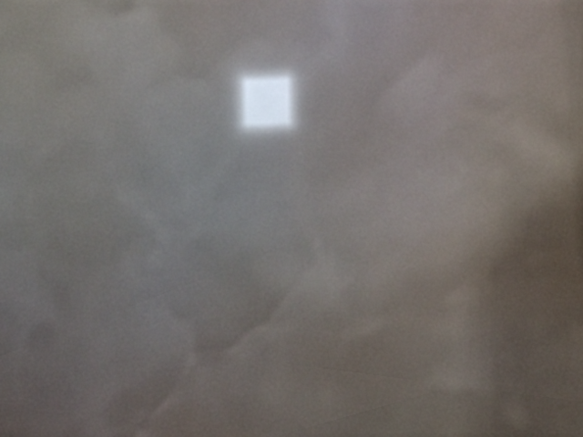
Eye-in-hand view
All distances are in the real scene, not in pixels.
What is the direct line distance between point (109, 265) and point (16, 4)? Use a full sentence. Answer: From point (109, 265) to point (16, 4) it is 5.2 cm.
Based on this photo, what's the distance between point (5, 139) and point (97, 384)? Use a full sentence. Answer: As the crow flies, point (5, 139) to point (97, 384) is 4.9 cm.
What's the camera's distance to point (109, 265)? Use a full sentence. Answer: The camera sees point (109, 265) at a depth of 14.2 cm.
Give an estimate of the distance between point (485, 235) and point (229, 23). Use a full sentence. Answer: The actual distance between point (485, 235) and point (229, 23) is close to 5.8 cm.
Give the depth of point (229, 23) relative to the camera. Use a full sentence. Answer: The depth at point (229, 23) is 13.8 cm.
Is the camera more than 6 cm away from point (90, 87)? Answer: yes
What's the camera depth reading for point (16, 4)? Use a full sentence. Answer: The estimated depth of point (16, 4) from the camera is 14.4 cm.
